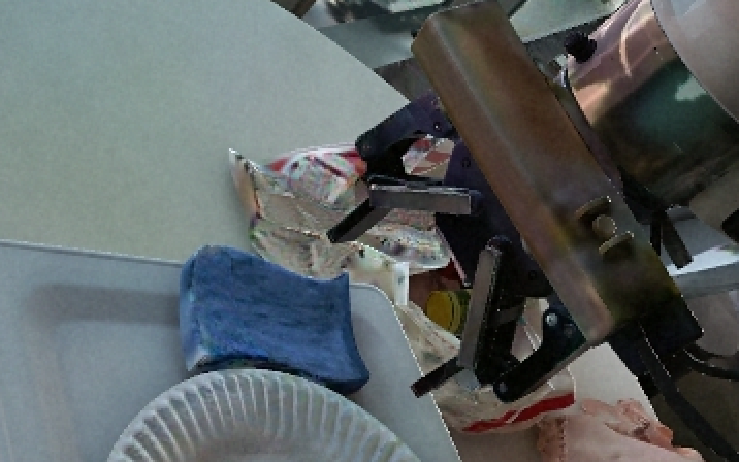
Q: Compute the depth of the blue kitchen sponge at column 223, row 304 in camera coordinates. (in centimetres) No need to be exact.
A: 51 cm
Q: Given the spot at column 110, row 320 and the spot at column 248, row 58, return the one farther from the camera.
A: The spot at column 248, row 58
Q: What distance is the spot at column 205, row 304 from the camera at (centimetres)? No need to be exact.
A: 50 cm
Q: Depth of the spot at column 599, row 366 minus depth of the spot at column 521, row 291 (centimetres)? No need to be exact.
A: 61 cm
